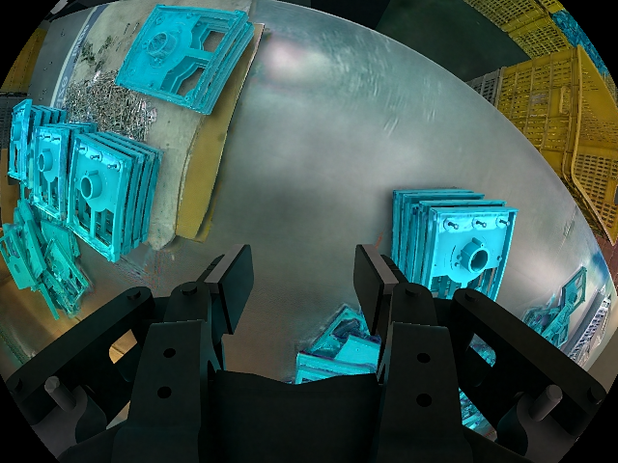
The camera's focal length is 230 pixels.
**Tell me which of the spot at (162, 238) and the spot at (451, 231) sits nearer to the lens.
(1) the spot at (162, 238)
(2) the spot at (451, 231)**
(2) the spot at (451, 231)

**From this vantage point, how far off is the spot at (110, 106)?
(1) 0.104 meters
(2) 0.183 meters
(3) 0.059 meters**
(2) 0.183 meters

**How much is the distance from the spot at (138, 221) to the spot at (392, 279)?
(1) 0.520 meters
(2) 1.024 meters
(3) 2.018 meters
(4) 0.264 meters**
(4) 0.264 meters

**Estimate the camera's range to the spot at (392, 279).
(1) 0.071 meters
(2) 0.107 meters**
(1) 0.071 meters

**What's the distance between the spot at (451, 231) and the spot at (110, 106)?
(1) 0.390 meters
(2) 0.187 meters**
(1) 0.390 meters

